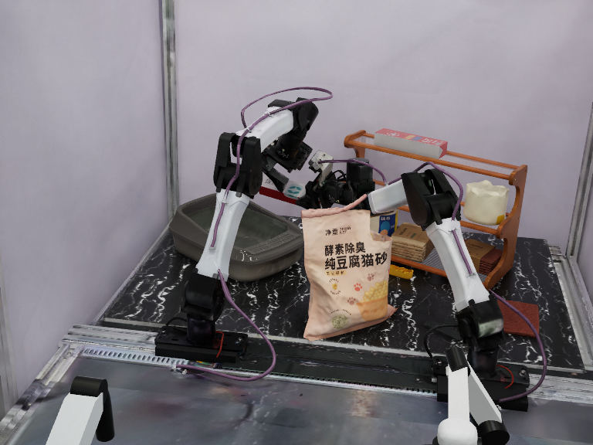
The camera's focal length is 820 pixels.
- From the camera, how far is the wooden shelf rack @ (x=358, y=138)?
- 2.33 meters
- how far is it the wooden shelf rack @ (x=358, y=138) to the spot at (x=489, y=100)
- 0.39 meters
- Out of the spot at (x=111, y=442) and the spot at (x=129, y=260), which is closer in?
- the spot at (x=111, y=442)
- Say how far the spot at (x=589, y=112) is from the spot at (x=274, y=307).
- 1.06 meters
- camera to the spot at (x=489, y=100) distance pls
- 2.34 meters
